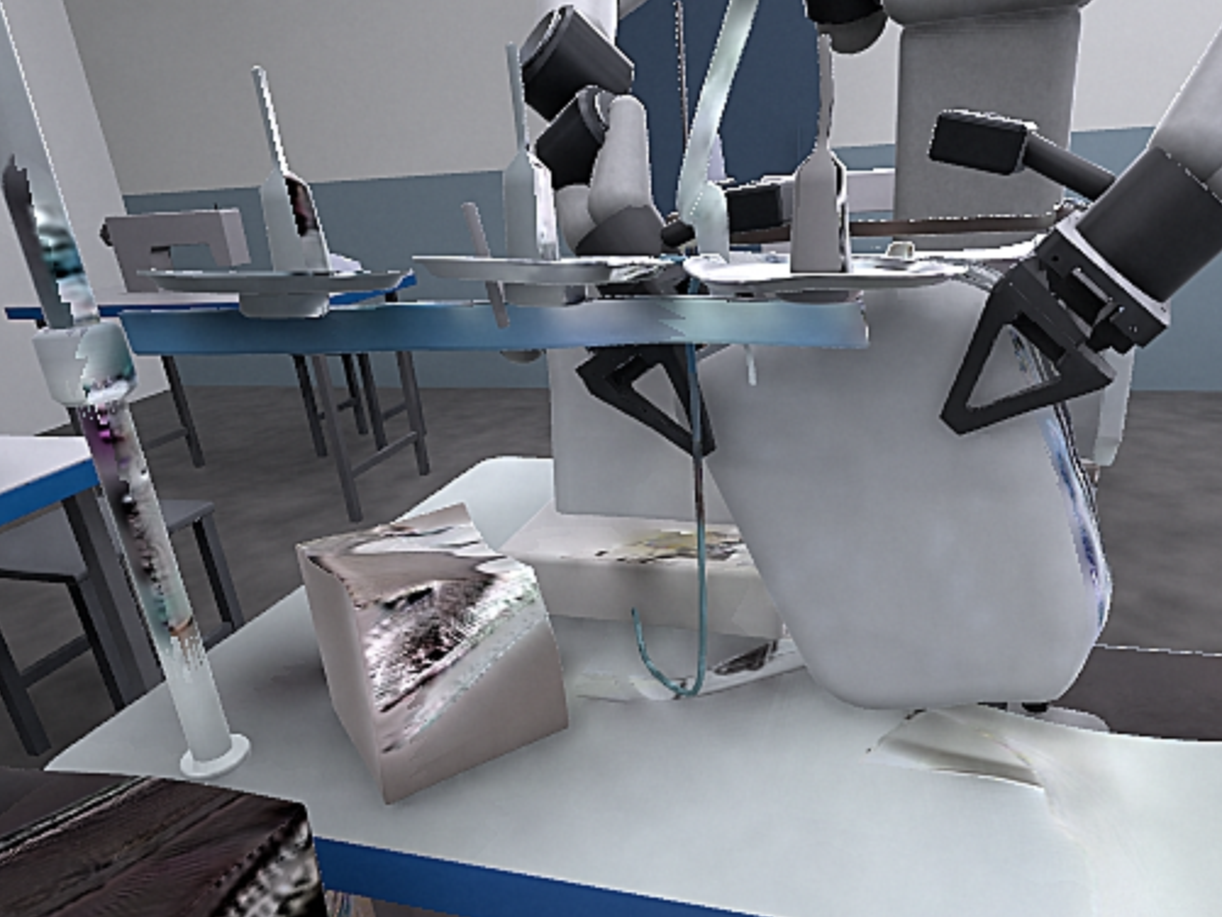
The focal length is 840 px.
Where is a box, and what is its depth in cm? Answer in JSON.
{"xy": [391, 640], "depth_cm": 44.4}
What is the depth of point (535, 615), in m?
0.49
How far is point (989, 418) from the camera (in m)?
0.42
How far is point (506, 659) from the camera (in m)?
0.49
